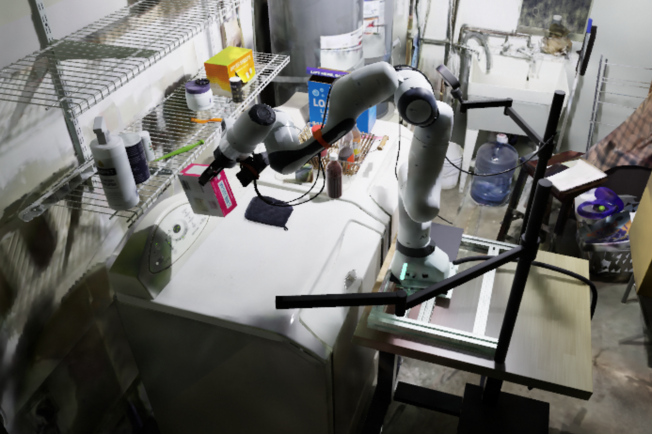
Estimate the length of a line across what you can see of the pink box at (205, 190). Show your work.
Real size ≈ 14.1 cm
Edge pixels: (187, 199), (228, 181)
Size in pixels = √((228 − 187)² + (199 − 181)²) = 45 px
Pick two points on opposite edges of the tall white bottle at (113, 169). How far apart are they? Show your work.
Real size ≈ 27.2 cm
Edge pixels: (98, 116), (126, 210)
Size in pixels = √((126 − 98)² + (210 − 116)²) = 98 px
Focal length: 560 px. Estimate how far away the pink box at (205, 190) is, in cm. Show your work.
Distance from the camera = focal length × real size / size in pixels = 560 × 14.1 / 45 = 175.5 cm
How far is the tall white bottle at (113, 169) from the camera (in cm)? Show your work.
Distance from the camera = focal length × real size / size in pixels = 560 × 27.2 / 98 = 155.4 cm
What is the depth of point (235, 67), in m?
2.127
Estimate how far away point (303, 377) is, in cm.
172.7
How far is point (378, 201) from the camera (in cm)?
225.6
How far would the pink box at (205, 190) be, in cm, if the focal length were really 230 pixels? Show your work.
Distance from the camera = focal length × real size / size in pixels = 230 × 14.1 / 45 = 72.1 cm
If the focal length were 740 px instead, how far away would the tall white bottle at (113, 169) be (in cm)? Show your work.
Distance from the camera = focal length × real size / size in pixels = 740 × 27.2 / 98 = 205.4 cm
